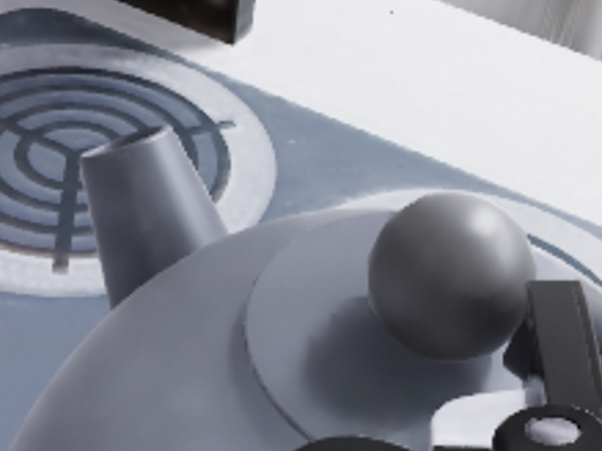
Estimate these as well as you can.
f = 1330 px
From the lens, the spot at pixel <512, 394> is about 0.142 metres away.
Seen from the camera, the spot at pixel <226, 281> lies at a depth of 0.196 metres.
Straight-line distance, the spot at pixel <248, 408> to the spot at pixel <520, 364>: 0.037 metres.
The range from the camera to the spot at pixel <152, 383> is 0.185 metres.
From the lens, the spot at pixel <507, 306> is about 0.169 metres away.
